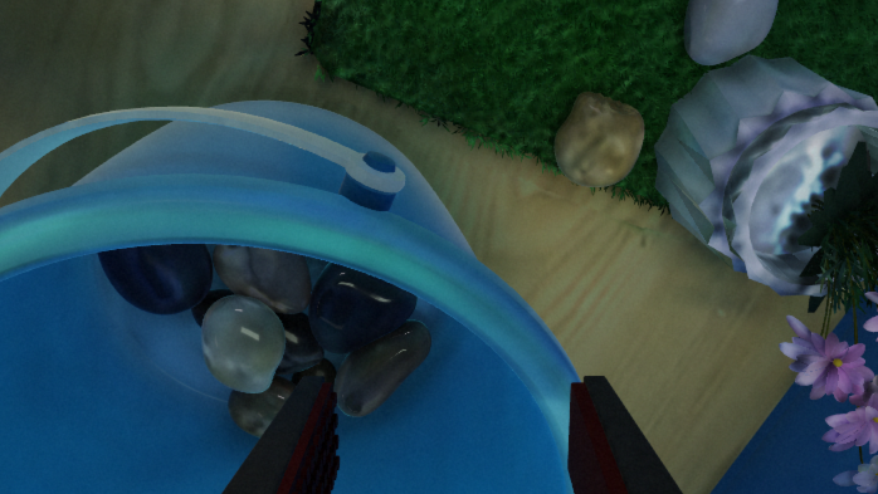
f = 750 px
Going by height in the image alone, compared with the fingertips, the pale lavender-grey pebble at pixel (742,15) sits higher.
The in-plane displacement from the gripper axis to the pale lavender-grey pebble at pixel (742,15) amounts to 119 mm right and 97 mm up.
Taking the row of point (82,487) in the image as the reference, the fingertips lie above it.
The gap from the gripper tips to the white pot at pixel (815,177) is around 226 mm.
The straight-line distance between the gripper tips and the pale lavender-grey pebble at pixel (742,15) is 231 mm.
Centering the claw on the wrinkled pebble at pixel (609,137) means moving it 66 mm right and 46 mm up.
